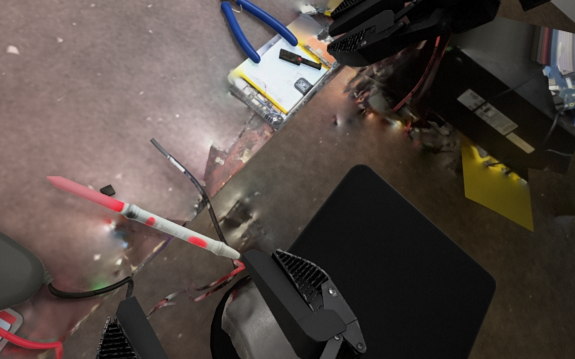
**Question:** Compared with the black module @ (287, 57), is the yellow angular sheet @ (511, 196) closer to the camera? Answer yes or no.
**Answer:** No

**Question:** Compared with the dark grey corded teardrop @ (1, 277), is the blue handled pliers @ (289, 37) closer to the camera? Answer yes or no.
**Answer:** No

**Question:** Compared with the black cord @ (195, 182), is the spot at pixel (4, 348) closer to the camera? Answer yes or no.
**Answer:** Yes

**Question:** Compared with the spot at pixel (99, 357), is the test probe @ (74, 189) closer to the camera? Answer yes or no.
**Answer:** No

